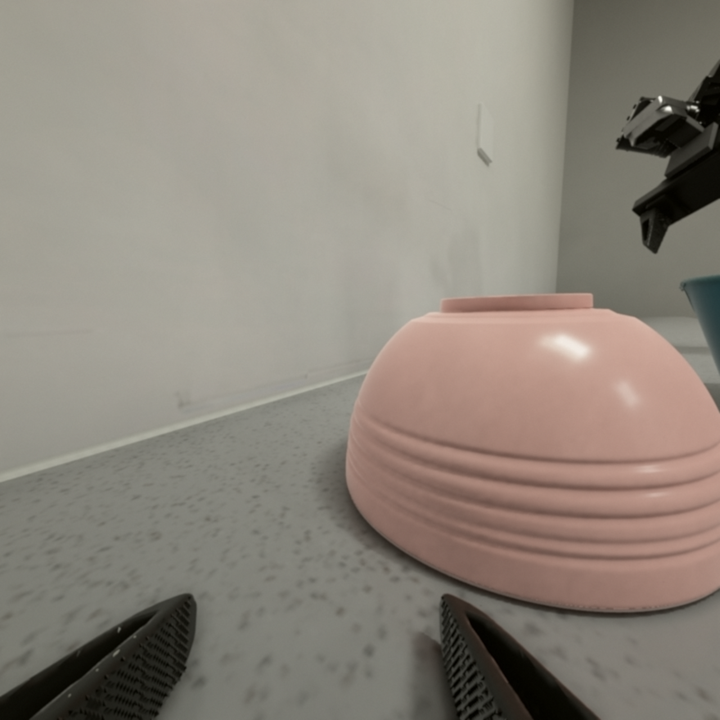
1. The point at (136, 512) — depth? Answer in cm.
13.3 centimetres
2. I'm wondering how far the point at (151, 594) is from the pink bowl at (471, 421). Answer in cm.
10.3 centimetres
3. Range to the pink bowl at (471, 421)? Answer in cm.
9.5 centimetres
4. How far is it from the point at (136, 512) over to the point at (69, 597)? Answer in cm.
4.1 centimetres
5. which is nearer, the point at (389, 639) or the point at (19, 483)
The point at (389, 639)
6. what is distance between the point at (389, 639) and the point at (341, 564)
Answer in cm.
2.7 centimetres
